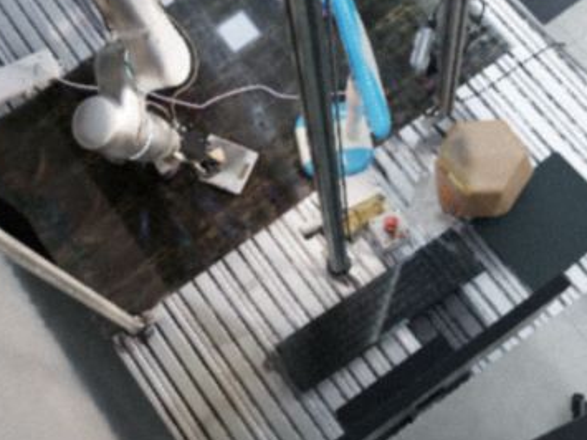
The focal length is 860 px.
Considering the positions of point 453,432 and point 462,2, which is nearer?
point 462,2

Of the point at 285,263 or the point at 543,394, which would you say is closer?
the point at 285,263

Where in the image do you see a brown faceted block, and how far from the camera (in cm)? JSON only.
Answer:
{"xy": [483, 166], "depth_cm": 172.2}

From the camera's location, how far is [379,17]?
2034 mm

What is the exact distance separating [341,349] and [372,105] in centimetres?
53.8

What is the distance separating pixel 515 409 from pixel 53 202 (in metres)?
1.409

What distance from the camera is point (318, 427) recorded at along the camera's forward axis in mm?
1787

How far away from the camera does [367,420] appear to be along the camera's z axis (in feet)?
4.403

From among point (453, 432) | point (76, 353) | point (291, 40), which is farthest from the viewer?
point (453, 432)

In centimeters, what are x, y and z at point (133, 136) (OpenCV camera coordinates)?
(-29.4, -15.3, 157.4)

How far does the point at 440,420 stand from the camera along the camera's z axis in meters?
2.483

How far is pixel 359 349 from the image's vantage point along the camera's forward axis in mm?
1793

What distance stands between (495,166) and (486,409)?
3.313 feet

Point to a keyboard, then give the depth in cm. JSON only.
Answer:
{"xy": [321, 341], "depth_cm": 180.4}

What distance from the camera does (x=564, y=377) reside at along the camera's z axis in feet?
8.166

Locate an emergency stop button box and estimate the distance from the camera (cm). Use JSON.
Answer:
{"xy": [392, 229], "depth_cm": 177.4}

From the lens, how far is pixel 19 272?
2.075m

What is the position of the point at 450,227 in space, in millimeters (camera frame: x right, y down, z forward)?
(341, 16, 1886)

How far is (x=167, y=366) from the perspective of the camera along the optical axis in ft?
6.029

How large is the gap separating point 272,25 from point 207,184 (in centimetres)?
42.0
